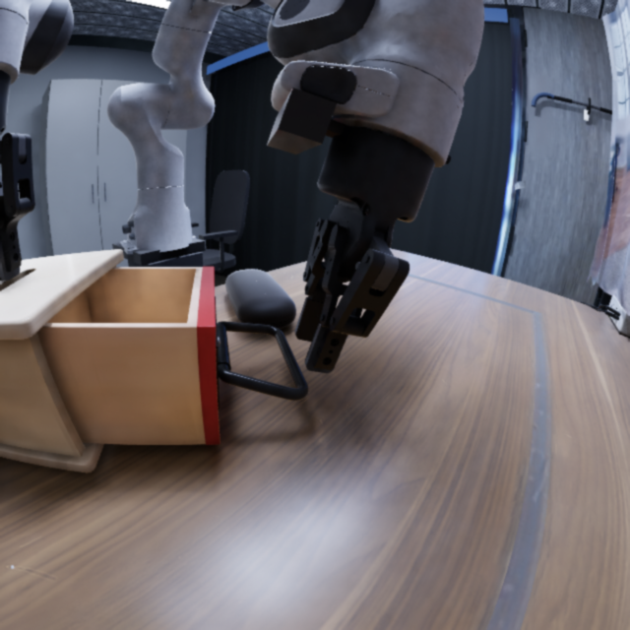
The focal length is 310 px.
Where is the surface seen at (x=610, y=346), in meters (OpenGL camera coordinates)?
(0.492, -0.053, -0.353)

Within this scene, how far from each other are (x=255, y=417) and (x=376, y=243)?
0.151 m

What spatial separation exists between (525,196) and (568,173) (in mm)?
309

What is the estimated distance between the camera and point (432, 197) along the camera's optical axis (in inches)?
66.63

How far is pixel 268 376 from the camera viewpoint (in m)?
0.273

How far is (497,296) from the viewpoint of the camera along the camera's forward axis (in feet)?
1.733

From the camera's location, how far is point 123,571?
0.099 metres

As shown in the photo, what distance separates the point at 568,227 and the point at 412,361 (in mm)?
1717

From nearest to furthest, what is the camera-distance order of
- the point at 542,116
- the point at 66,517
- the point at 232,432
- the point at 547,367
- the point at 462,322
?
the point at 66,517, the point at 232,432, the point at 547,367, the point at 462,322, the point at 542,116

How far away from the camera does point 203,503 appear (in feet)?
0.492

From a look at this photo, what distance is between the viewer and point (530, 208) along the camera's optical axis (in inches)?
55.28

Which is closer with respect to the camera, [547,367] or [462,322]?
[547,367]

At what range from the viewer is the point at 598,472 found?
0.154 meters

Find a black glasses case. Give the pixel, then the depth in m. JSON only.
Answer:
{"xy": [278, 307], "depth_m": 0.337}

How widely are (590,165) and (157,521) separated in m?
2.065

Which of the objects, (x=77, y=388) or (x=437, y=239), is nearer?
(x=77, y=388)

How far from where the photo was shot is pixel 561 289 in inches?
55.46

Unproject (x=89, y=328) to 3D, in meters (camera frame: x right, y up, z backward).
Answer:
(-0.118, -0.007, -0.134)
